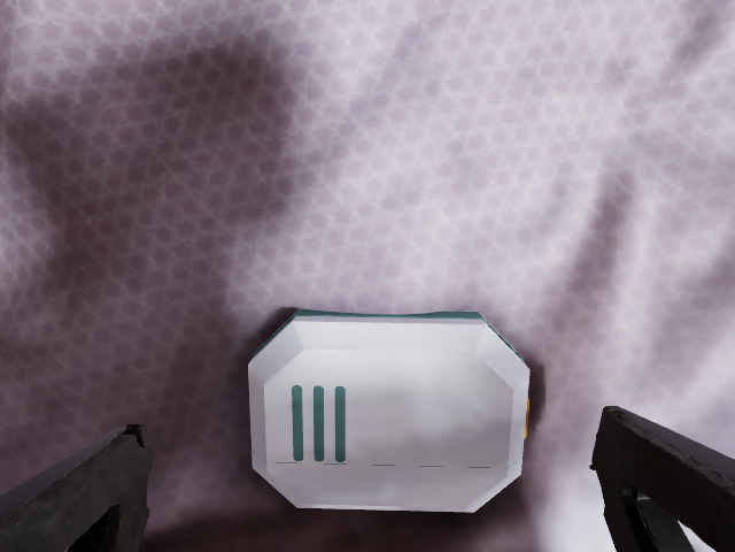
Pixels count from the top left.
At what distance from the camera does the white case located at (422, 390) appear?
I'd say 3.8in.

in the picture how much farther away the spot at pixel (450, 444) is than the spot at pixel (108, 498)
The spot at pixel (450, 444) sits 0.8in further back.

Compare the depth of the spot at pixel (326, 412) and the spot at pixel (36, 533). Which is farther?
The more distant is the spot at pixel (326, 412).

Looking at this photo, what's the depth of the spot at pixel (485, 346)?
3.8in.

